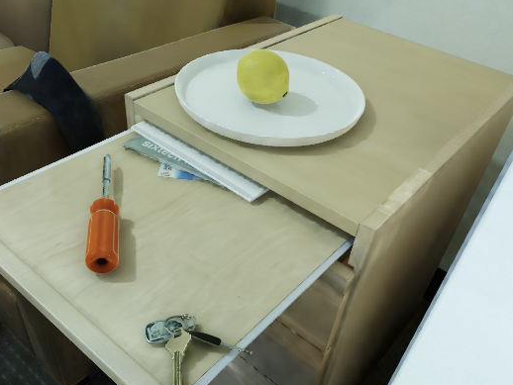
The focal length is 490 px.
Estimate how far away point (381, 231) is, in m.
0.515
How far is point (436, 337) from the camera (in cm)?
21.2
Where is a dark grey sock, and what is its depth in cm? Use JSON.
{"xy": [45, 88], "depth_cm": 69.1}
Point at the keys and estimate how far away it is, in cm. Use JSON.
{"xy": [178, 346], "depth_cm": 40.6}
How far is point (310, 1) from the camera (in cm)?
122.4
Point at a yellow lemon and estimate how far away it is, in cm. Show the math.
Position in the image: (266, 83)
Edges: (263, 49), (263, 103)
Size in the image = 103 − 49 = 54 px
Actual size ≈ 6.8 cm
Distance from the camera = focal length × actual size ÷ size in the image = 490 × 6.8 ÷ 54 = 61.7 cm
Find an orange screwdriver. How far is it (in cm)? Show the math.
Position in the image: (98, 223)
Edges: (90, 213), (118, 214)
Size in the image = √((118 − 90)² + (214 − 213)²) = 28 px
Actual size ≈ 2.9 cm
Distance from the camera = focal length × actual size ÷ size in the image = 490 × 2.9 ÷ 28 = 50.8 cm
